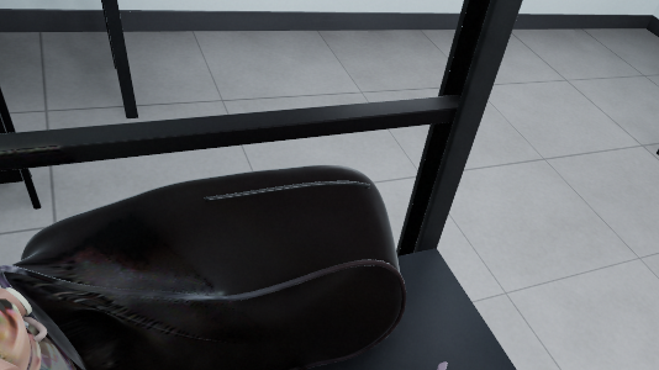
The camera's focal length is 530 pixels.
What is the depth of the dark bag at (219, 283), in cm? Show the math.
Physical size ≈ 27.0 cm
Opposite edges: (48, 338), (392, 229)
Size in pixels = √((392 - 48)² + (338 - 229)²) = 361 px
Distance from the camera = focal length × physical size / size in pixels = 530 × 27.0 / 361 = 39.6 cm
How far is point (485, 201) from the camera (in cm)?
197.6
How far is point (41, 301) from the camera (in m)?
0.344
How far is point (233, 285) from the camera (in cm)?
41.4
